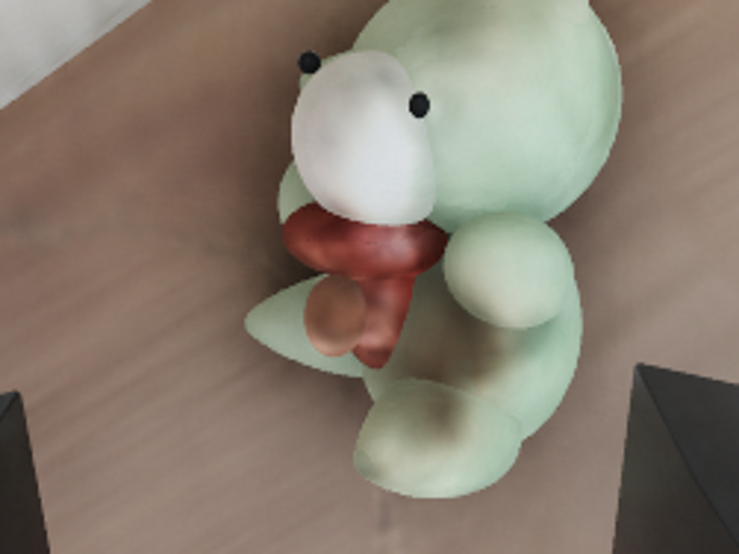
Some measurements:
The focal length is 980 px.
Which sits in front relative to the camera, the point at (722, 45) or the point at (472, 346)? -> The point at (472, 346).
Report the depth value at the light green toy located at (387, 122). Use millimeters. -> Approximately 116 mm.
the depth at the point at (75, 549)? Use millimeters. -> Approximately 164 mm.
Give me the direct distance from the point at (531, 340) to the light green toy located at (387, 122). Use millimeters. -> Approximately 34 mm.
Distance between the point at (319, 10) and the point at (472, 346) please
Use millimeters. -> Approximately 57 mm.
